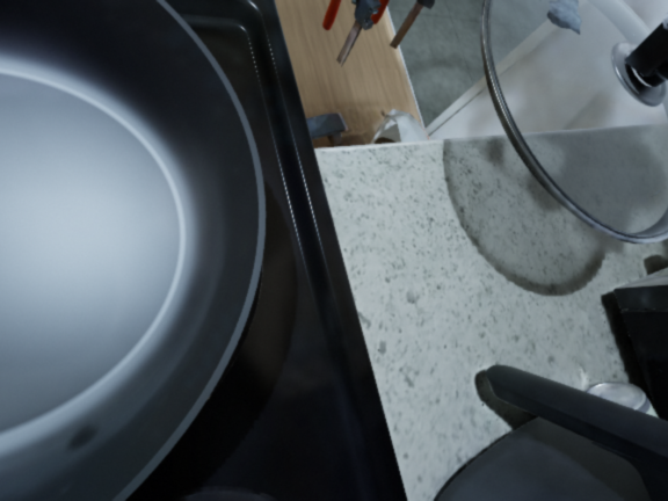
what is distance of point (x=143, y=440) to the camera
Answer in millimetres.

112 mm

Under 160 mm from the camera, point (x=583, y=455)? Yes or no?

No

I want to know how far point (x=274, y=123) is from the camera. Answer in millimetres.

228 mm

